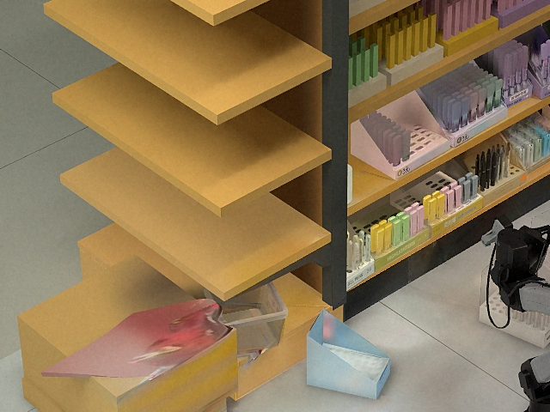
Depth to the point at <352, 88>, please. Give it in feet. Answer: That's 14.0 feet.
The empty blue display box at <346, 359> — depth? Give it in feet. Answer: It's 14.4 feet away.
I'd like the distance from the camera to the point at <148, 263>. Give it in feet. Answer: The depth is 14.3 feet.
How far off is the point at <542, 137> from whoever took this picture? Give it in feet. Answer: The camera is 15.8 feet from the point at <542, 137>.
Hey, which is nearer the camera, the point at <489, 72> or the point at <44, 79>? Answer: Pretty sure it's the point at <489, 72>.
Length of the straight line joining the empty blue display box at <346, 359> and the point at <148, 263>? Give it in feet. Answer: My estimate is 1.6 feet.
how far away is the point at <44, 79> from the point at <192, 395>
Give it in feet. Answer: I'd say 4.9 feet.
